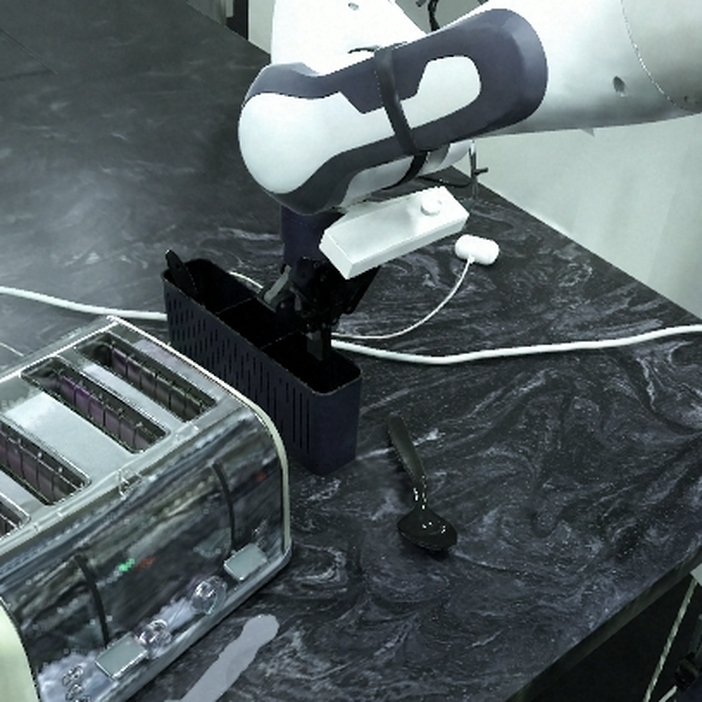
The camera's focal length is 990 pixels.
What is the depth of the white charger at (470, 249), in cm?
134.4
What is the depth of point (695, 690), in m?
0.966
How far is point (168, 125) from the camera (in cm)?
152.9
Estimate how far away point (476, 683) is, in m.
0.830
